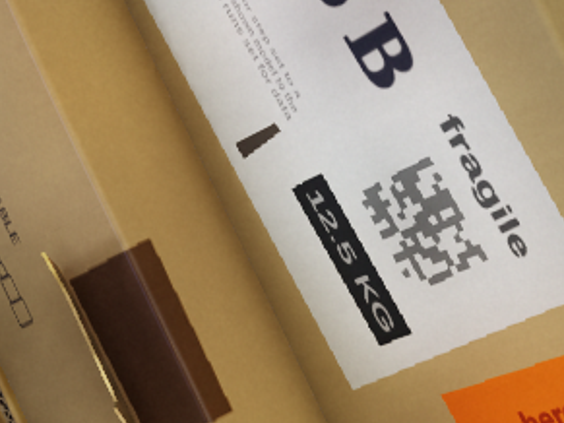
Input: Find the depth of point (510, 363). (in meters) No need to be exact.
Output: 0.58m
Input: Check whether the distance from the camera to point (165, 408) exceeds 0.3m. Return a boolean.
Output: true
Input: what is distance of point (330, 235) to the camera
(in meters) No need to be exact.
Output: 0.62m
